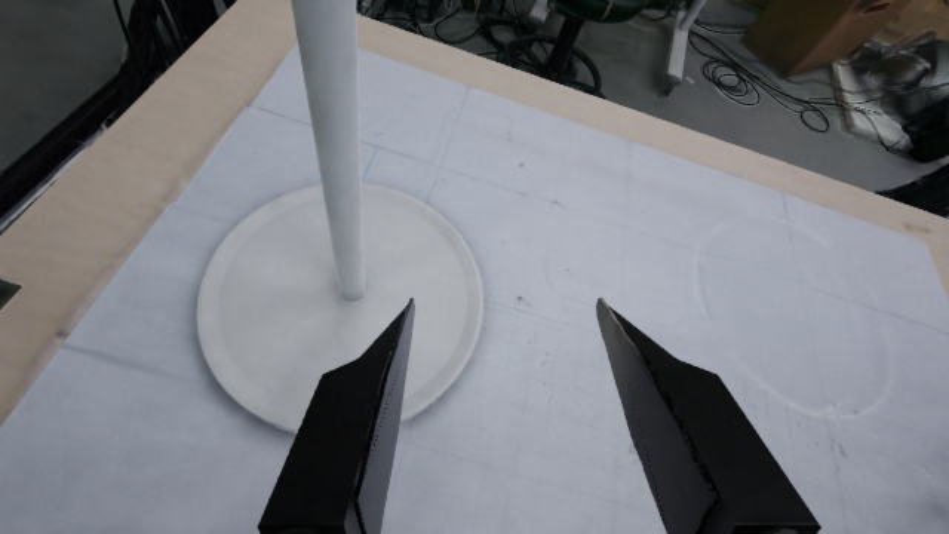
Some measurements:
### hey which is nearer the gripper tips, pixel 14,244 or pixel 65,445?
Options: pixel 14,244 | pixel 65,445
pixel 65,445

### how far in front of the tool tip is pixel 590,147, along the approach
Options: 38.7 cm | 25.8 cm
38.7 cm

### Is pixel 590,147 left or right of the gripper, and by how much?
Options: left: 12.4 cm | right: 12.4 cm
right: 12.4 cm

